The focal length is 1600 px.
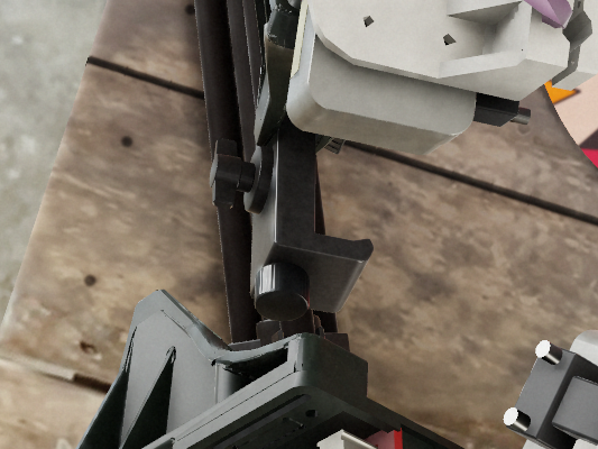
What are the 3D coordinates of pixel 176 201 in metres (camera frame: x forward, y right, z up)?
(0.749, -0.057, 0.011)

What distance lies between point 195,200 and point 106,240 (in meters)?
0.046

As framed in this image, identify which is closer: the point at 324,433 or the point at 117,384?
the point at 324,433

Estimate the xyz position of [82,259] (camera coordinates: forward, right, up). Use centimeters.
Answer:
(73.6, -10.0, -1.6)

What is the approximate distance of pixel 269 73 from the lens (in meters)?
0.488

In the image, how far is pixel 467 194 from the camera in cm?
77.6

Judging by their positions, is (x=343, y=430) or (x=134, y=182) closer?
(x=343, y=430)

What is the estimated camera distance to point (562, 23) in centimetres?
35.5

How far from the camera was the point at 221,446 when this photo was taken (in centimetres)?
38.8

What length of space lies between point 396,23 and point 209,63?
37.6 centimetres

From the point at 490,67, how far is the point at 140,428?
13.9 cm

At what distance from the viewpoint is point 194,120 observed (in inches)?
29.82

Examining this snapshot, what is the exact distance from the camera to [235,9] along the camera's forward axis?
2.434ft

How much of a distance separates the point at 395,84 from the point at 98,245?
1.243ft

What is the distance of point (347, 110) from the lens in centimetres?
37.6

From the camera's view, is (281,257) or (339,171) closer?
(281,257)

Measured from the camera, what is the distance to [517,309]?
2.528 feet
